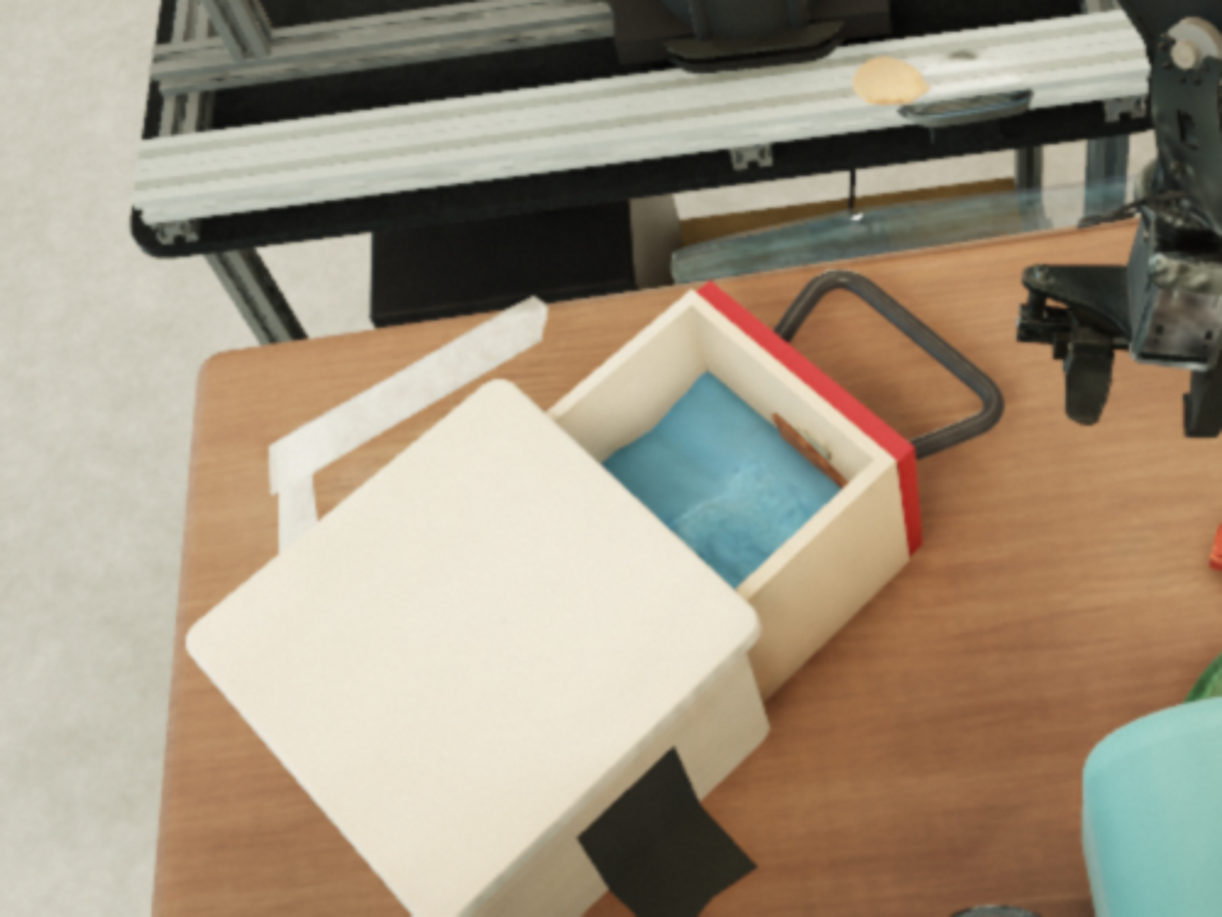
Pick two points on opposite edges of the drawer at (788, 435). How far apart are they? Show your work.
Real span ~ 14.0 cm
Opposite edges: (677, 303), (901, 568)
Apparent span = sqrt((901 - 677)**2 + (568 - 303)**2) = 347 px
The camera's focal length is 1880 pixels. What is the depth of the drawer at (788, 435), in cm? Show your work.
Distance = focal length * real span / apparent span = 1880 * 14.0 / 347 = 75.9 cm
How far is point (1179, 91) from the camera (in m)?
0.573
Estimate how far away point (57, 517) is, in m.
1.617
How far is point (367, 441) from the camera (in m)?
0.830
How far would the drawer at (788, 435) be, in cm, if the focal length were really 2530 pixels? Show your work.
Distance = focal length * real span / apparent span = 2530 * 14.0 / 347 = 102.1 cm
